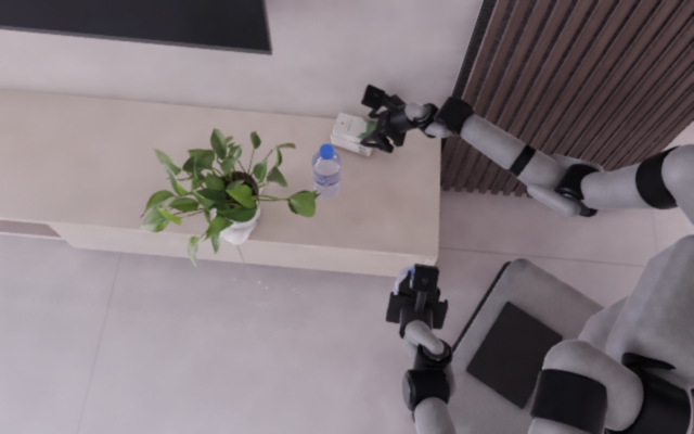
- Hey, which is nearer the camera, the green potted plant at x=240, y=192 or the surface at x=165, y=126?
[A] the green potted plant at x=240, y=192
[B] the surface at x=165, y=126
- [A]
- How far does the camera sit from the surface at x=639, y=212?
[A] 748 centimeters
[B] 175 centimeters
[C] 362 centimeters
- [B]
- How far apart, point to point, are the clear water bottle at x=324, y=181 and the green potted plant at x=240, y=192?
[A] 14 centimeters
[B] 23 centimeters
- [B]
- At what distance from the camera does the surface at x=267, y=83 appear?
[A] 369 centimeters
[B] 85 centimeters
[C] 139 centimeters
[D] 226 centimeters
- [C]
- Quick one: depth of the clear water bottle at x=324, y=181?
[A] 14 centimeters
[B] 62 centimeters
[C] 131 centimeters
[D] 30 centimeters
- [C]
